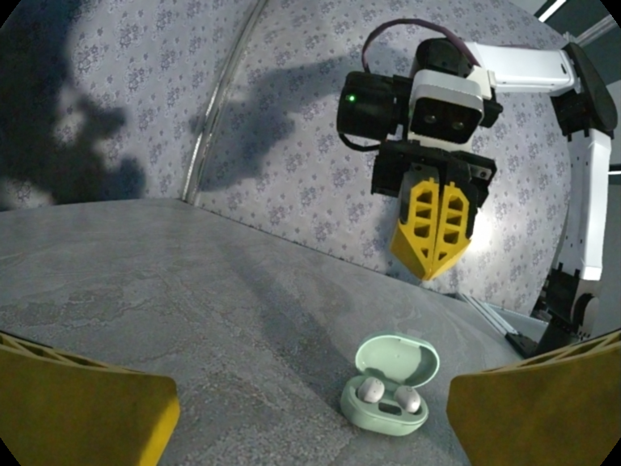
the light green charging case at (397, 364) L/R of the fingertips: Right
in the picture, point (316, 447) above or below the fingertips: Below
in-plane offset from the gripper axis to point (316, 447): 0.003 metres to the right / 0.060 metres down
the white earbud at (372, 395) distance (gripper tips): 0.095 metres
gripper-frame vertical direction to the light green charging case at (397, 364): Down
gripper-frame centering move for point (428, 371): 0.083 metres to the right / 0.037 metres down
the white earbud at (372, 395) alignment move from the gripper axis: 0.036 metres to the right / 0.038 metres down
